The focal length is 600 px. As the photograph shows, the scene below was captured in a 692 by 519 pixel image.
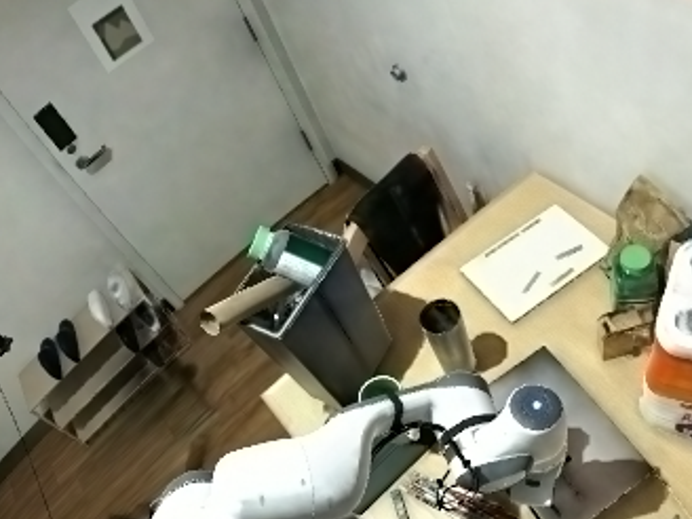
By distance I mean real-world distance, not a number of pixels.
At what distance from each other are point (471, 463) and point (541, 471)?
138 millimetres

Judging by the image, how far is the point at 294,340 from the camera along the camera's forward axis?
1.02 m

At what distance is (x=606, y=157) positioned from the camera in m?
1.22

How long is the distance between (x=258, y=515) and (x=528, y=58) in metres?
1.07

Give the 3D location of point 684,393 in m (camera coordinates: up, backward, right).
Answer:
(-0.208, -0.857, 0.557)

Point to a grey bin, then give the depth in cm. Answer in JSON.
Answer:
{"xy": [355, 336], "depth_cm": 119.0}

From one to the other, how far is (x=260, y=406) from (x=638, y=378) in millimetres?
1574

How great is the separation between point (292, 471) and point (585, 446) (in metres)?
0.62

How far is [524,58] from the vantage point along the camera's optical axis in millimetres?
1246

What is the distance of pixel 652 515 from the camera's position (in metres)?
0.89

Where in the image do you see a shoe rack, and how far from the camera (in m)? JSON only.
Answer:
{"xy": [91, 336], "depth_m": 2.351}

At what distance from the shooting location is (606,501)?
92.4 cm

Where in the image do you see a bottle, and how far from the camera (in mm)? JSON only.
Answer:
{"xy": [290, 250], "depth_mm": 1060}

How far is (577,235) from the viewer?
132.9 cm

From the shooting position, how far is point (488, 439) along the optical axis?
73.7 cm

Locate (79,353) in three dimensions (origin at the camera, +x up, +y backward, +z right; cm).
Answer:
(-34.1, -229.7, -111.0)

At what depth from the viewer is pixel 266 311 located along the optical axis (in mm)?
1152
